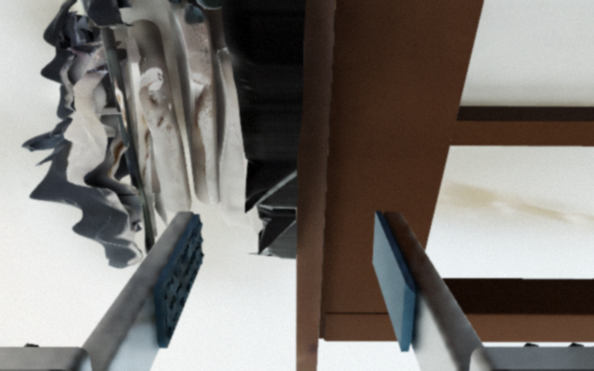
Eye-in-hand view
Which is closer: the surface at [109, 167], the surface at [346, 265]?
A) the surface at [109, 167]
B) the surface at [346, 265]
B
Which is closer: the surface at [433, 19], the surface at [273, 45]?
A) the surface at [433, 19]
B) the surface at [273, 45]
B
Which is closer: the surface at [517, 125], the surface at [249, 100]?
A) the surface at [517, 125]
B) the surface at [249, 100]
B
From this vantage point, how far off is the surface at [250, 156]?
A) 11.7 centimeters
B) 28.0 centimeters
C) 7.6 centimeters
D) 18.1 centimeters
D
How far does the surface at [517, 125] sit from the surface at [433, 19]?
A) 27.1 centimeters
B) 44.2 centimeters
B
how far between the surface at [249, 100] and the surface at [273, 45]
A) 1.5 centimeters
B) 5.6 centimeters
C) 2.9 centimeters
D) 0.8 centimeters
C
